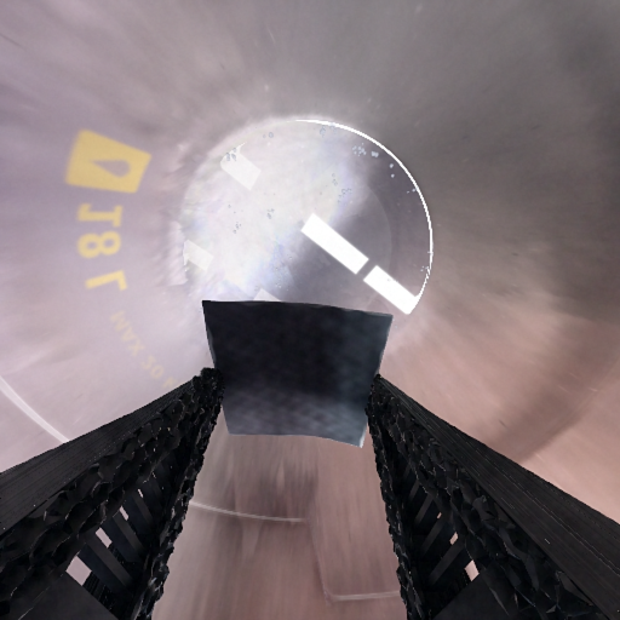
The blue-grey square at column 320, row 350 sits 8.7 cm from the camera.
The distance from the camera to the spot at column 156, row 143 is 13.3 cm.
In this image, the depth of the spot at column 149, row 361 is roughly 18.3 cm.
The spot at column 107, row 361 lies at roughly 15.4 cm from the camera.
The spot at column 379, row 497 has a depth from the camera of 16.5 cm.
